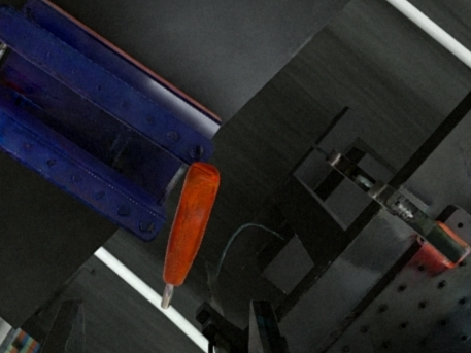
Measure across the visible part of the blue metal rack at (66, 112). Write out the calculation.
Actual size: about 11.8 cm
Edges: (42, 175), (122, 51)
Apparent size = sqrt((122 - 42)^2 + (175 - 51)^2) = 148 px
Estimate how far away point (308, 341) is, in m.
0.43
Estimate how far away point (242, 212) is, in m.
1.44
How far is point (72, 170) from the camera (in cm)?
34.5
